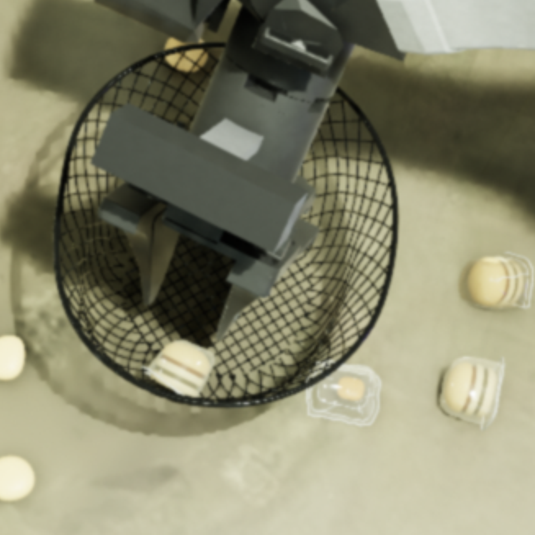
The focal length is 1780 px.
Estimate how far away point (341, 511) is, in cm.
96.7
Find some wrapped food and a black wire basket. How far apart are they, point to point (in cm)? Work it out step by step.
Wrapped food: at (187, 373), depth ~ 94.9 cm
Black wire basket: at (352, 349), depth ~ 89.1 cm
Gap across the image ~ 9.3 cm
Depth gap = 94.9 - 89.1 = 5.8 cm
Straight-line distance = sqrt(gap across the image**2 + depth gap**2) = sqrt(9.3**2 + 5.8**2) = 11.0 cm
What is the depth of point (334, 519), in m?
0.965
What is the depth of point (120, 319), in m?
0.987
